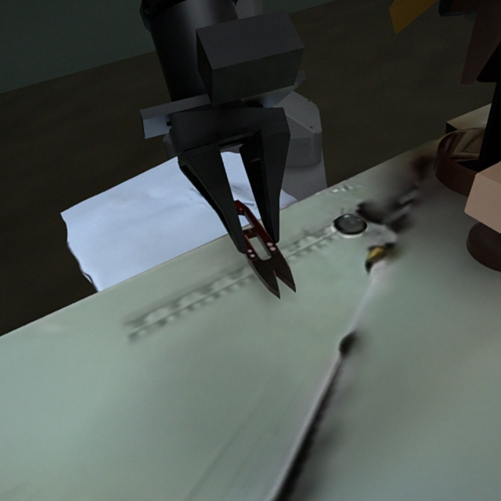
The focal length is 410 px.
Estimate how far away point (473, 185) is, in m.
0.270
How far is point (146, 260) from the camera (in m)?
0.527
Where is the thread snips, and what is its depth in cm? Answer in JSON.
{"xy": [269, 264], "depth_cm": 27.6}
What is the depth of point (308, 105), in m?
1.302
